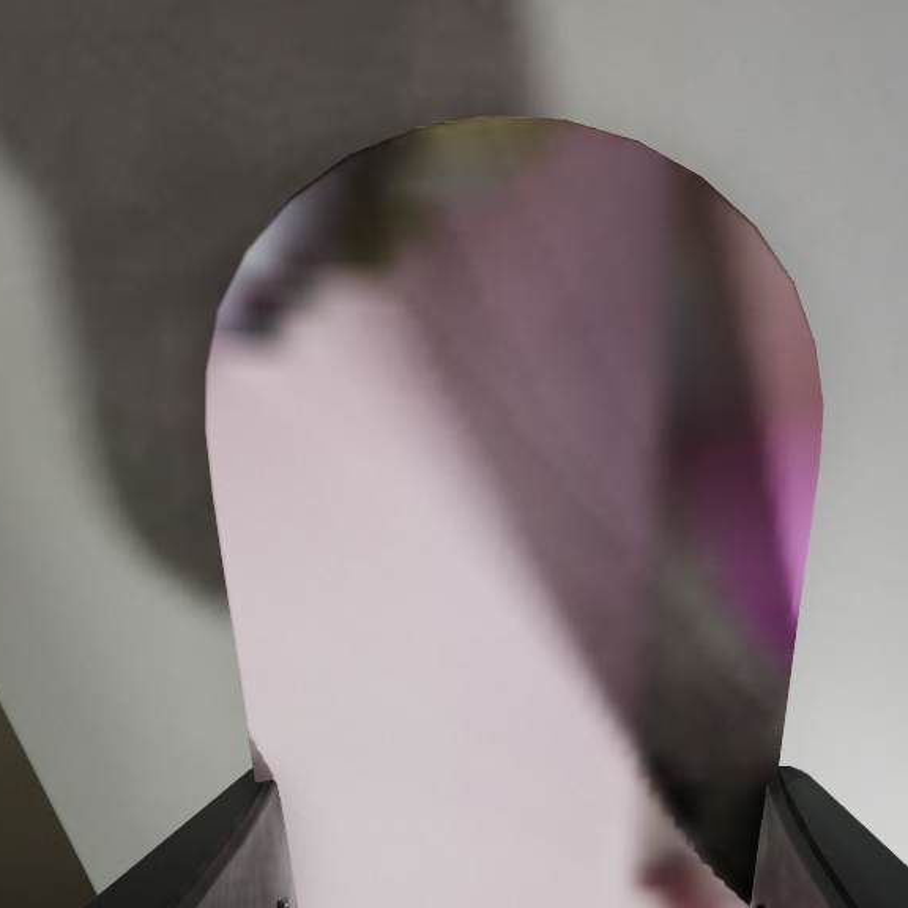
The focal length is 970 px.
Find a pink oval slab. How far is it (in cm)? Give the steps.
Position in the image: (536, 568)
Opposite edges: (214, 511), (813, 511)
Apparent size = 813 - 214 = 599 px
True size ~ 4.8 cm
Depth = focal length * true size / apparent size = 970 * 4.8 / 599 = 7.8 cm
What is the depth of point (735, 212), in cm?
6.8
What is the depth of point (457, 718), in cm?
8.7
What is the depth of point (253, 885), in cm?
8.0
